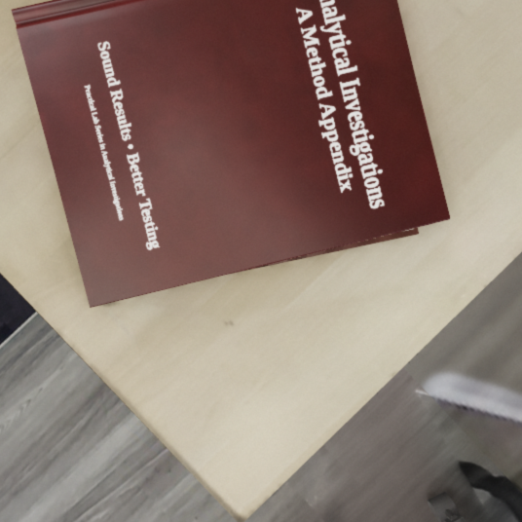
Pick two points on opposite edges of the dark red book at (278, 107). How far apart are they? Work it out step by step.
Actual size: about 24.1 cm
Opposite edges: (50, 159), (415, 76)
Size in the image = sqrt((415 - 50)^2 + (159 - 76)^2) = 374 px
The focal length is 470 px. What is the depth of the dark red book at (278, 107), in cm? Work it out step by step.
Distance = focal length * actual size / size in the image = 470 * 24.1 / 374 = 30.3 cm
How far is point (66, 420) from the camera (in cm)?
120.1
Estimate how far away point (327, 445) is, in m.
1.222
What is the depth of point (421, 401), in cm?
122.8
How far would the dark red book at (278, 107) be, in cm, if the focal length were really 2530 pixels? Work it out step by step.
Distance = focal length * actual size / size in the image = 2530 * 24.1 / 374 = 163.0 cm
